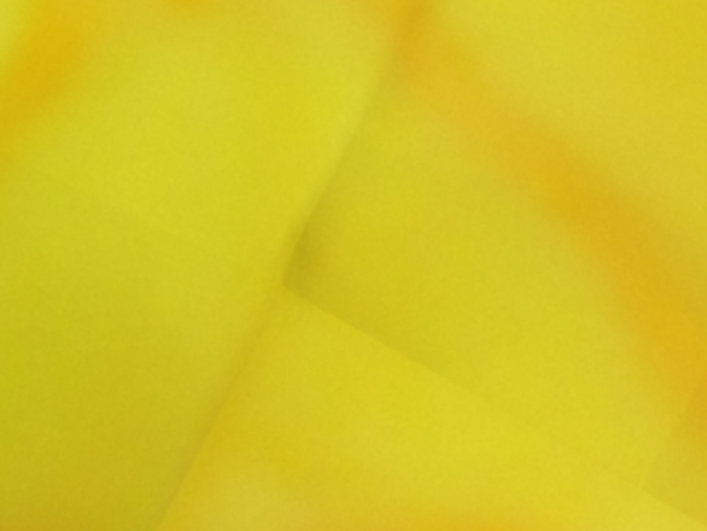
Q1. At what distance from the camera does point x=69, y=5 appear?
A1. 16.3 inches.

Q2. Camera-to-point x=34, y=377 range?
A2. 16.7 inches.

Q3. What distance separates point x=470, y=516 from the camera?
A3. 16.7 inches.

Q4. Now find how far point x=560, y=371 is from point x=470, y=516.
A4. 0.7 inches.

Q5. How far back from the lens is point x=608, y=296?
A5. 16.5 inches.

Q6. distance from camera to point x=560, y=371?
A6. 16.6 inches.

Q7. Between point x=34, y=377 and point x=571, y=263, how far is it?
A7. 2.2 inches.

